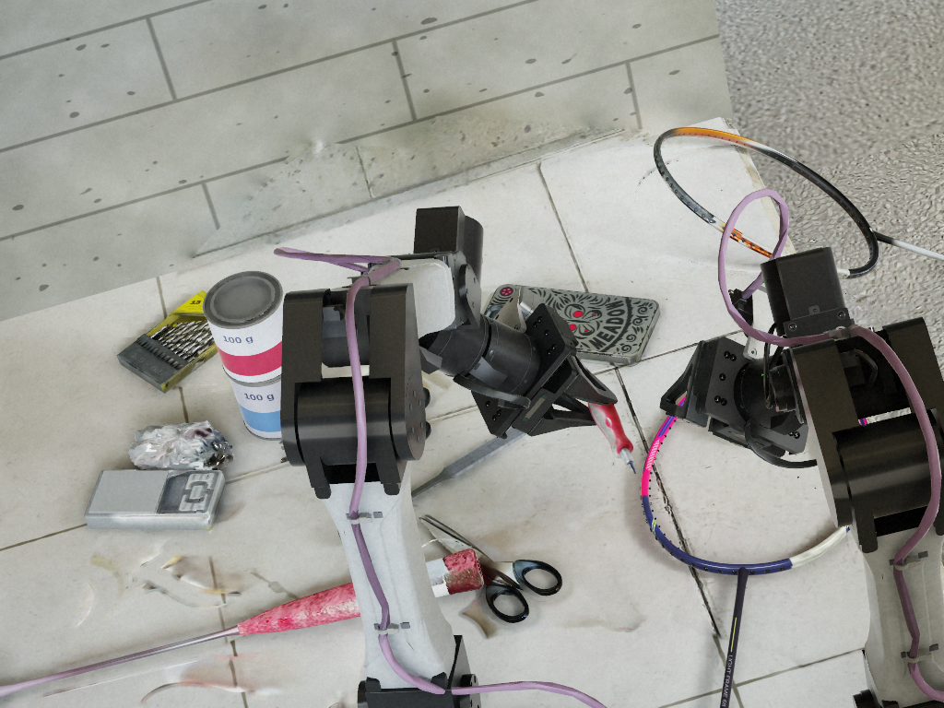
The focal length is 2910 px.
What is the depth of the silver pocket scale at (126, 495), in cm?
266.4
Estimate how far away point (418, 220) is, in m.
2.36
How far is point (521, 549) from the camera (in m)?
2.50
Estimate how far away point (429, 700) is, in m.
2.17
